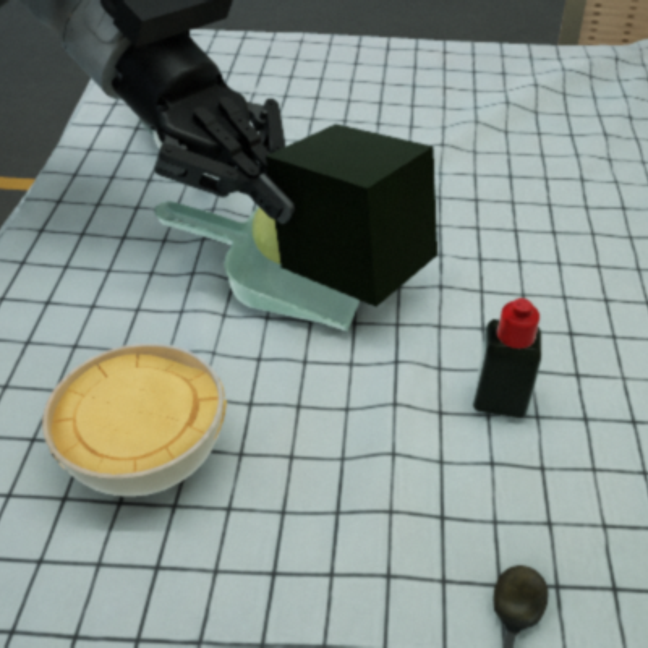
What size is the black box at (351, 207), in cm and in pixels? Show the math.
True size ≈ 14.4 cm
Endpoints: (348, 126), (355, 297)
Apparent size = sqrt((355 - 348)^2 + (297 - 126)^2) = 171 px
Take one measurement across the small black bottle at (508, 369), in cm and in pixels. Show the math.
True size ≈ 4.3 cm
Endpoints: (479, 364), (537, 374)
Apparent size = sqrt((537 - 479)^2 + (374 - 364)^2) = 59 px
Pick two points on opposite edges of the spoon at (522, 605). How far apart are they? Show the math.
True size ≈ 3.8 cm
Endpoints: (512, 567), (528, 628)
Apparent size = sqrt((528 - 512)^2 + (628 - 567)^2) = 63 px
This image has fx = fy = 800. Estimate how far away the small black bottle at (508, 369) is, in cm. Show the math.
Distance from the camera = focal length * true size / apparent size = 800 * 4.3 / 59 = 58.3 cm
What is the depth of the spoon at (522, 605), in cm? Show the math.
Distance from the camera = focal length * true size / apparent size = 800 * 3.8 / 63 = 48.3 cm
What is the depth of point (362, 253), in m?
0.613
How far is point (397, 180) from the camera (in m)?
0.604
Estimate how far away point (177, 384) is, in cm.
56.3
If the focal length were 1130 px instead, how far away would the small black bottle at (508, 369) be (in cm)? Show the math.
Distance from the camera = focal length * true size / apparent size = 1130 * 4.3 / 59 = 82.4 cm
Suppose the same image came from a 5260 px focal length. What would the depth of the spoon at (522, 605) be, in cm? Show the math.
Distance from the camera = focal length * true size / apparent size = 5260 * 3.8 / 63 = 317.3 cm
